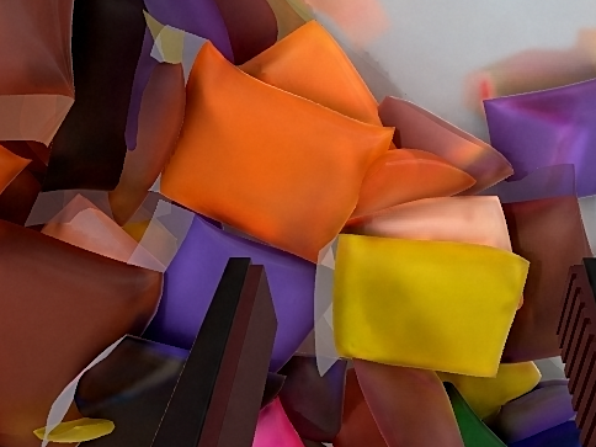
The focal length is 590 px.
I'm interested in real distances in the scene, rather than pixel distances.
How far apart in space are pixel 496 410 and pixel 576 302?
0.484 ft

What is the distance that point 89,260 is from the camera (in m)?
0.18

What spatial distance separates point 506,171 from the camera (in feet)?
0.61

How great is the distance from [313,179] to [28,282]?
78 mm

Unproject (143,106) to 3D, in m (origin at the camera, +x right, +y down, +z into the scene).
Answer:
(-0.039, -0.031, 0.170)

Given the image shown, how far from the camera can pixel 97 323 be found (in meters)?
0.18

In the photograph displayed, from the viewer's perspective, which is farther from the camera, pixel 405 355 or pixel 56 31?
pixel 405 355

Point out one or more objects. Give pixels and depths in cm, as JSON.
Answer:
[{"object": "yellow bag", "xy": [403, 324], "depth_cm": 19.2}]

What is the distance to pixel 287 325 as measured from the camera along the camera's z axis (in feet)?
0.67

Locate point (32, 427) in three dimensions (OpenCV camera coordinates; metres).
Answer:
(-0.072, 0.057, 0.182)

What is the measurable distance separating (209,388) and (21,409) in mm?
94

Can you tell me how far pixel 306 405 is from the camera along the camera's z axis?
23.2 cm

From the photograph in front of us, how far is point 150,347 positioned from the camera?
18.0 centimetres

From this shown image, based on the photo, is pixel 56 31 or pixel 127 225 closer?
pixel 56 31

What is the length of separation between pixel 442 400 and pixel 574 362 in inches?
4.12

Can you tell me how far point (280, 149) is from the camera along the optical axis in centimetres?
17.3

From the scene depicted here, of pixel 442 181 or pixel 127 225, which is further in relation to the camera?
pixel 127 225

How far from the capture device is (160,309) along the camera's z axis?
190 mm
